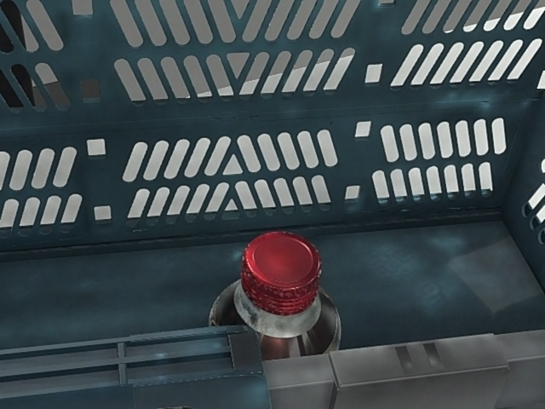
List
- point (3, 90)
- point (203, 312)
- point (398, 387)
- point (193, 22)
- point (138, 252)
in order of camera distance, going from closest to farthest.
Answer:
point (398, 387)
point (203, 312)
point (138, 252)
point (3, 90)
point (193, 22)

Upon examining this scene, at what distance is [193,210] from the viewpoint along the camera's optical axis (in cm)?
59.0

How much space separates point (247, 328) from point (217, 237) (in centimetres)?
36.0

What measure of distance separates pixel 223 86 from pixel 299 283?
5.720 feet

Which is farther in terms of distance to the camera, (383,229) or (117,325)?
(383,229)

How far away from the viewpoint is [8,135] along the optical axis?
0.472m

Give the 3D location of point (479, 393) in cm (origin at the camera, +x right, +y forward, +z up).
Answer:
(5.4, 21.1, -4.9)

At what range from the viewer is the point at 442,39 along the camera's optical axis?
1.592 feet

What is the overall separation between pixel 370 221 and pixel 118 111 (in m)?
0.207

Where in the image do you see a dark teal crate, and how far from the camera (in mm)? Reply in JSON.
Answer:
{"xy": [138, 335], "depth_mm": 191}

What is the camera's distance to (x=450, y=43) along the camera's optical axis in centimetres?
48.8

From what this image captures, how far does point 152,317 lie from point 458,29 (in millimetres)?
257

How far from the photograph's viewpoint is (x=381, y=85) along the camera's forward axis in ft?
1.639

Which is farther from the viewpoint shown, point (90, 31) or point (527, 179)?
point (527, 179)

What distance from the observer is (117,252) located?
0.546 m

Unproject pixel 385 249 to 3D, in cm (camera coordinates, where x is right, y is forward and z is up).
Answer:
(7.9, 56.6, -3.1)

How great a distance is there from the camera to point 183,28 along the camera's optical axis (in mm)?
2258

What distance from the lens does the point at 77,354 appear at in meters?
0.188
